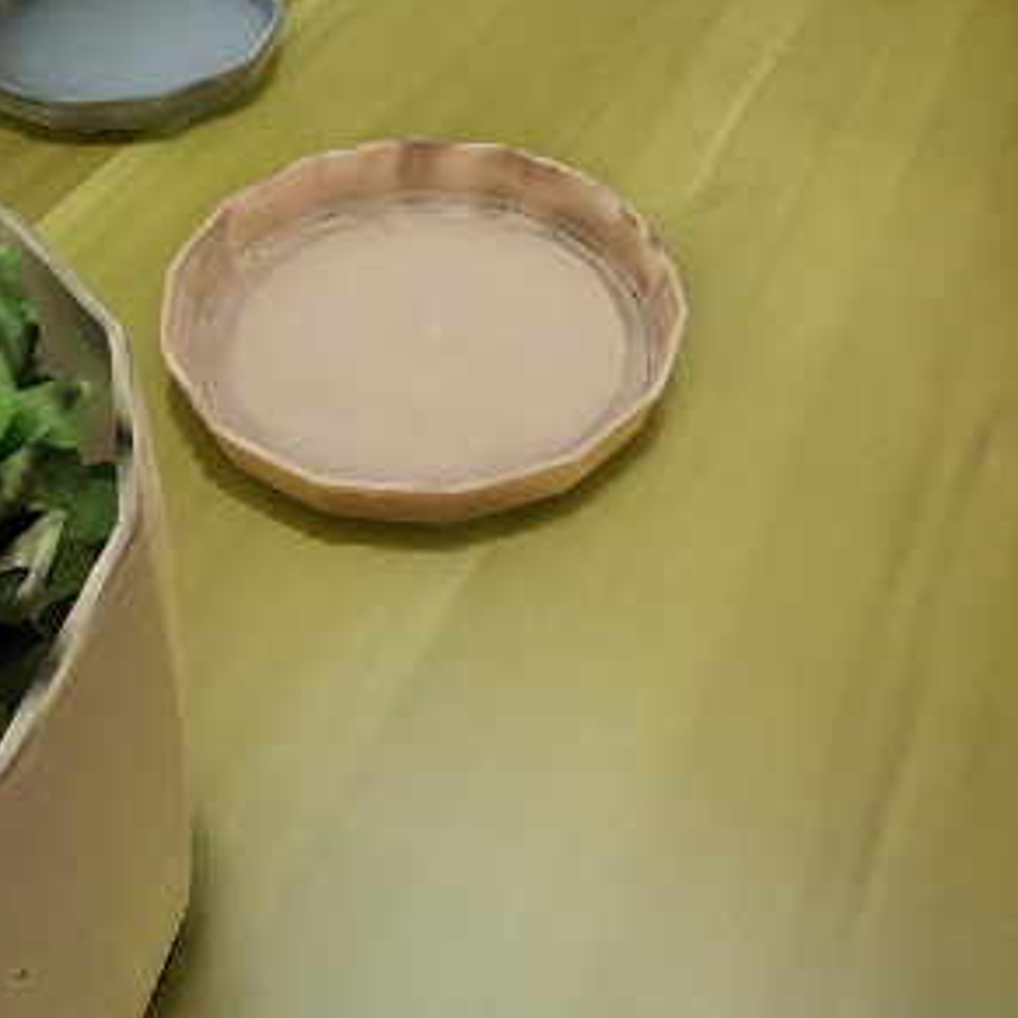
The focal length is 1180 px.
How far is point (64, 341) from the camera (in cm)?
17.0
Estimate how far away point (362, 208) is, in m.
0.365
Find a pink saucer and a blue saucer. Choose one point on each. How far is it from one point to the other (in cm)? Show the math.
Pink saucer: pixel (484, 386), depth ≈ 31.7 cm
Blue saucer: pixel (22, 47), depth ≈ 40.9 cm
Offset in the image plane ≈ 20.8 cm
Depth offset = 40.9 - 31.7 = 9.2 cm
Total distance = √(offset in the image plane² + depth offset²) = √(20.8² + 9.2²) = 22.7 cm
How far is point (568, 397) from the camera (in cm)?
31.8
